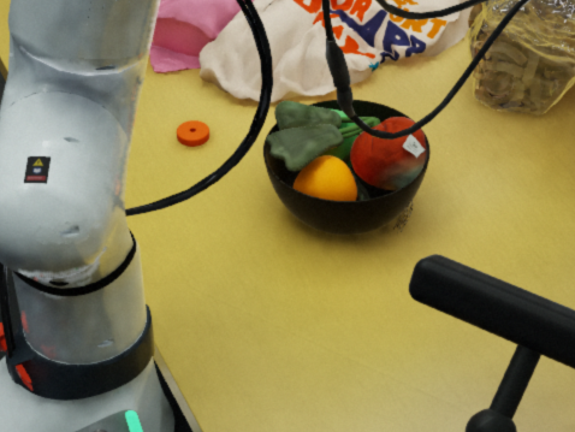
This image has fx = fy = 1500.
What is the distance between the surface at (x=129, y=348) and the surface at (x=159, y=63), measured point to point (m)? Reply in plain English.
Around 0.5 meters, point to point.
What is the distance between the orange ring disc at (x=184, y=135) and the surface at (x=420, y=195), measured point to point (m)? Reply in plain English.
Around 0.3 meters, point to point.
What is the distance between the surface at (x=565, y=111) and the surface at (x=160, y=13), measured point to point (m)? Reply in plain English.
Around 0.5 meters, point to point.
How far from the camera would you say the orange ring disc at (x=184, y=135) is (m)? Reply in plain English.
It's about 1.6 meters away.
